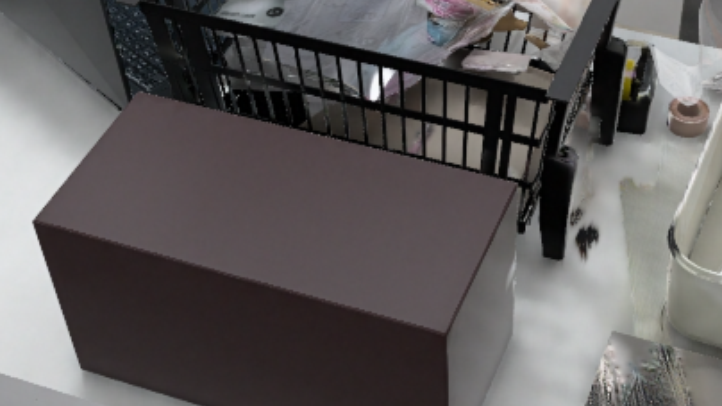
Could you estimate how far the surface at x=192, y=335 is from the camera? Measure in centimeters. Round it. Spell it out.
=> one hundred eighteen centimetres
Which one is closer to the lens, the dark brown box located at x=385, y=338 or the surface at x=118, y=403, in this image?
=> the dark brown box located at x=385, y=338
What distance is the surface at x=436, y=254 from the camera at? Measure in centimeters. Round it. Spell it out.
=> one hundred ten centimetres
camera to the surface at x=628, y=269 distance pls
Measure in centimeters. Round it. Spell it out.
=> one hundred thirty-four centimetres
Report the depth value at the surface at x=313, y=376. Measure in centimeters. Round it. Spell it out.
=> one hundred fifteen centimetres
